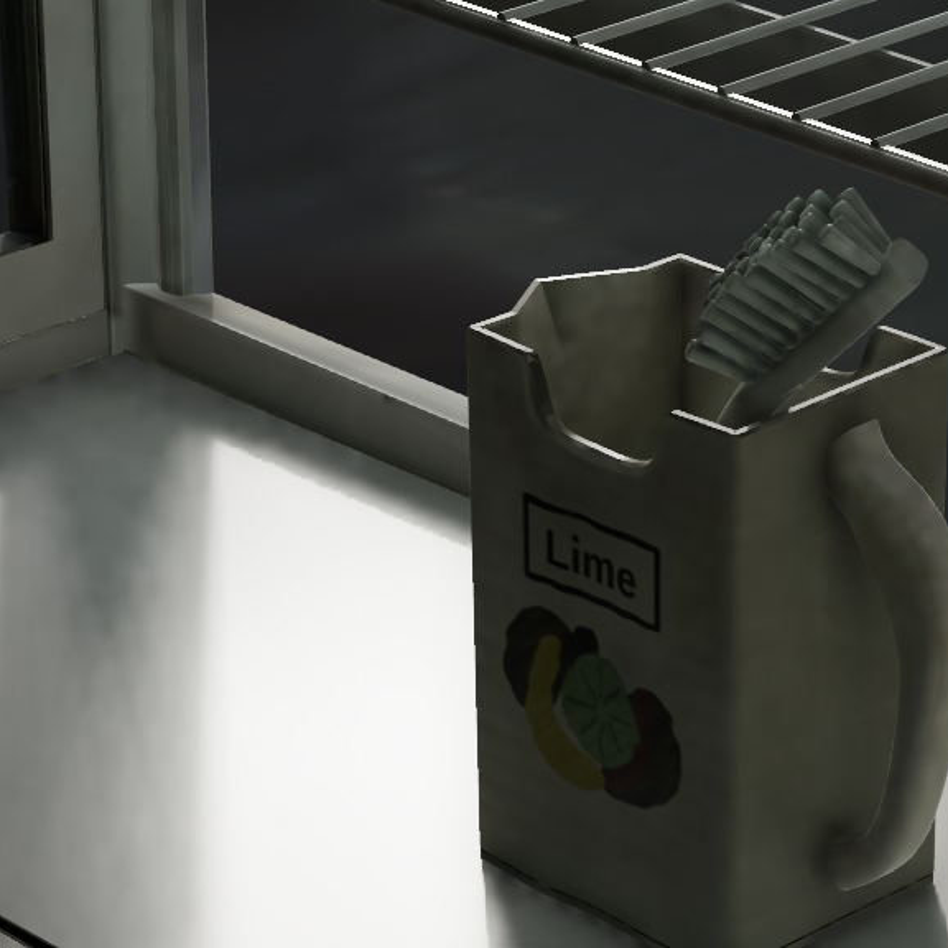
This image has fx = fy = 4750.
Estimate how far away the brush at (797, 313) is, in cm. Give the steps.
Physical span ~ 4.1 cm
Edges: (741, 250), (836, 357)
Span in pixels = sqrt((836 - 741)**2 + (357 - 250)**2) = 143 px
Distance = focal length * physical span / span in pixels = 4750 * 4.1 / 143 = 136.2 cm
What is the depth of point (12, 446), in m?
1.753
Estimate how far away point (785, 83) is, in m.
1.193
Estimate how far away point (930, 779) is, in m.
1.373
